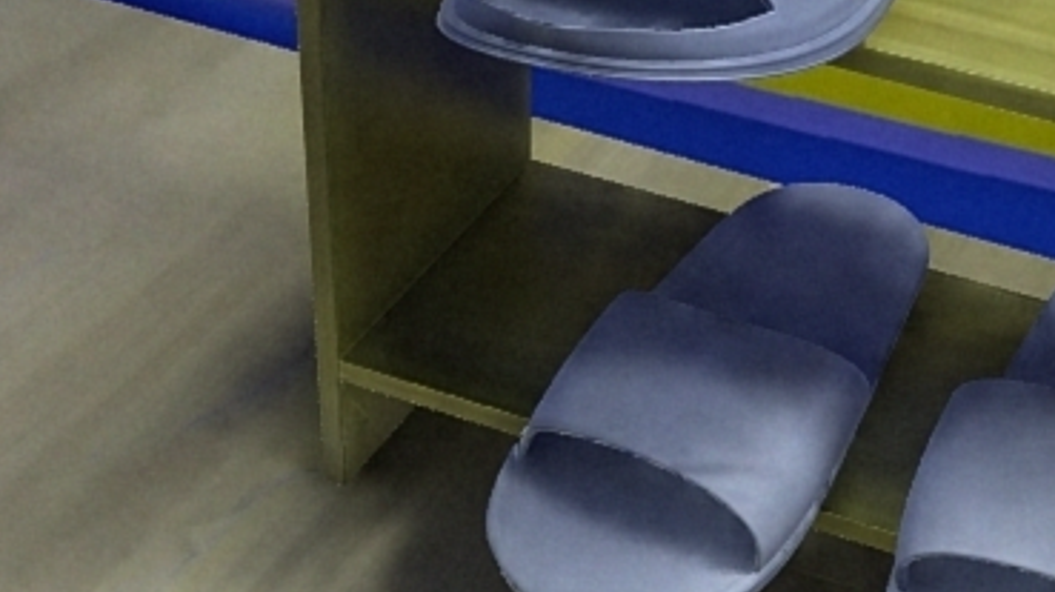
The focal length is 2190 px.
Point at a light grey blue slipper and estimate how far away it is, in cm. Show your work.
Location: (587, 536)
Opposite edges: (588, 331), (834, 479)
Span in pixels = √((834 − 588)² + (479 − 331)²) = 287 px
True span ≈ 10.0 cm
Depth = focal length × true span ÷ span in pixels = 2190 × 10.0 ÷ 287 = 76.3 cm
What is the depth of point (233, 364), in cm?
87.1
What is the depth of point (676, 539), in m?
0.704
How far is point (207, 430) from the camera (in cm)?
83.7
